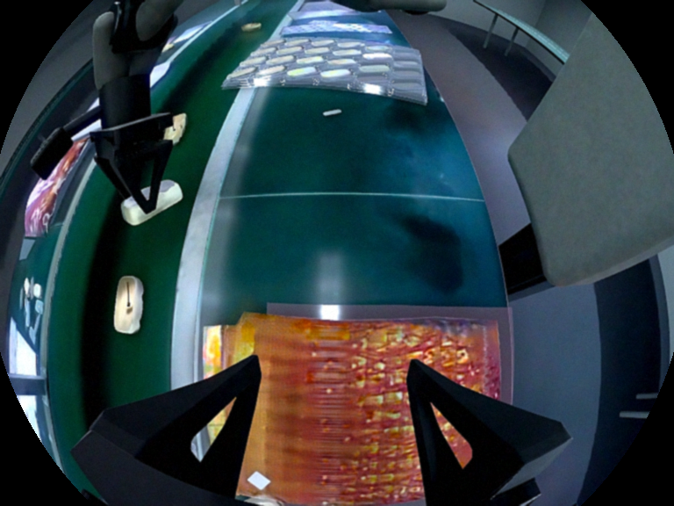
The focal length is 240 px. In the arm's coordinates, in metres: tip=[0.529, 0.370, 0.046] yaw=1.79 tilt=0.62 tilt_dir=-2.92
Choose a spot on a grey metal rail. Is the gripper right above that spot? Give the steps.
Grey metal rail: at (202, 224)
Spot straight below the gripper: (334, 354)
Error right in the image: about -0.185 m
Error up in the image: about 0.149 m
Image right, in the arm's axes = (cos(yaw), sin(yaw)) = (cos(1.79), sin(1.79)) = (-0.217, 0.976)
Image up, in the arm's axes = (-sin(yaw), cos(yaw)) = (-0.976, -0.217)
Move = error right * image right + error up * image up = -0.185 * (-0.217, 0.976) + 0.149 * (-0.976, -0.217) = (-0.105, -0.213) m
Target = tip + move = (0.529, 0.370) + (-0.105, -0.213) = (0.424, 0.157) m
Length of the move = sqrt((-0.105)^2 + (-0.213)^2) = 0.237 m
Lined up (within 0.02 m)? 0.237 >= 0.02, so no
